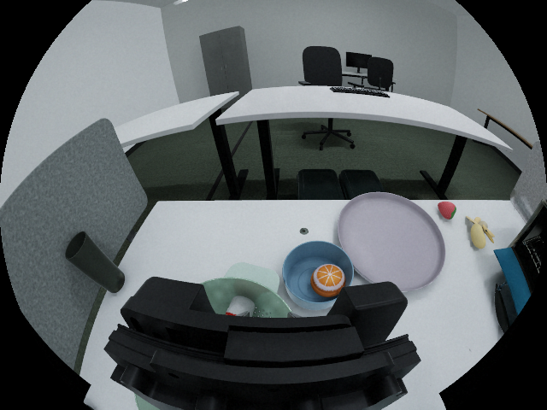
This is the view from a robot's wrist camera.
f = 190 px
Depth estimate for the plate at column 389, row 240, please.
[a] 73.1 cm
[b] 16.8 cm
[c] 35.1 cm
[c] 35.1 cm
Depth estimate for the point at column 463, row 219, please.
[a] 19.5 cm
[b] 35.0 cm
[b] 35.0 cm
Depth estimate for the computer keyboard at column 368, row 92, please.
[a] 39.6 cm
[b] 18.1 cm
[c] 86.7 cm
[d] 8.3 cm
[c] 86.7 cm
Depth estimate for the point at column 398, row 181, please.
[a] 84.0 cm
[b] 140.8 cm
[b] 140.8 cm
Depth estimate for the point at column 238, row 214, please.
[a] 46.1 cm
[b] 151.9 cm
[c] 25.4 cm
[d] 83.7 cm
[a] 46.1 cm
Depth estimate for the point at column 173, row 195, please.
[a] 238.9 cm
[b] 102.3 cm
[c] 156.3 cm
[c] 156.3 cm
Is the point at column 294, row 178 nearer to the point the photo was taken from than the point at column 232, row 172?
[a] No
[b] Yes
[a] No
